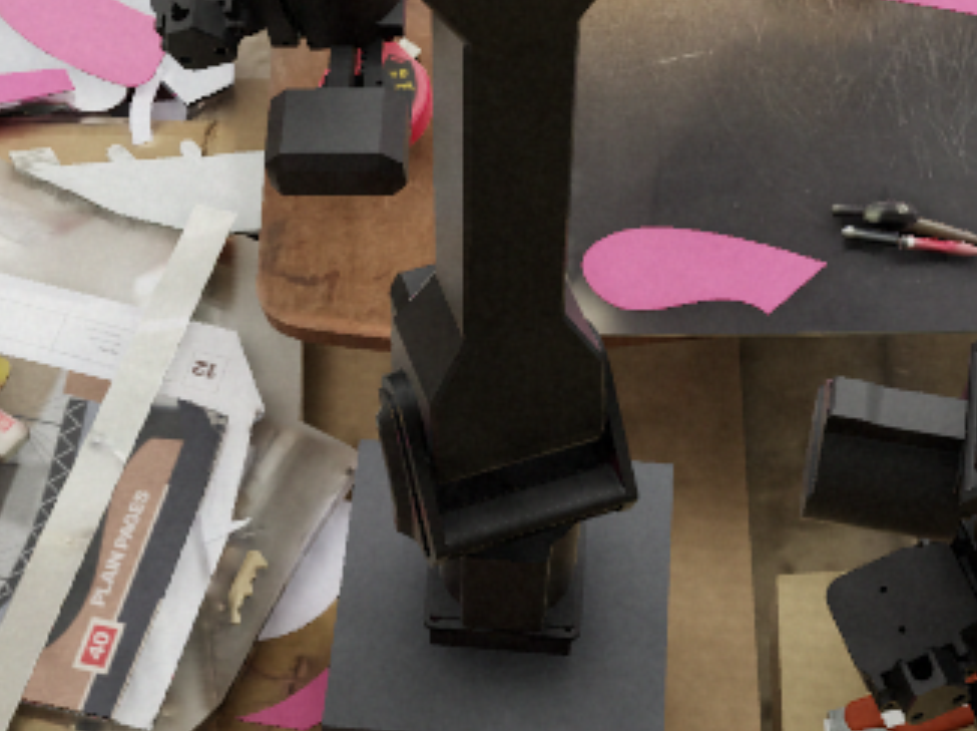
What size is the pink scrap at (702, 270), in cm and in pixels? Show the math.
Real span ~ 11.0 cm
Endpoints: (583, 266), (814, 275)
Span in the image = sqrt((814 - 583)**2 + (275 - 266)**2) = 231 px
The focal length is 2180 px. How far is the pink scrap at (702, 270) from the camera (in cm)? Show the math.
Distance from the camera = focal length * real span / span in the image = 2180 * 11.0 / 231 = 103.8 cm
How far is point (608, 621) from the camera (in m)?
0.922
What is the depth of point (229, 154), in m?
1.234
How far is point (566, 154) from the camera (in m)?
0.717
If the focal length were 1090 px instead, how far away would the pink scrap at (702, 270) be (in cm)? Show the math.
Distance from the camera = focal length * real span / span in the image = 1090 * 11.0 / 231 = 51.9 cm
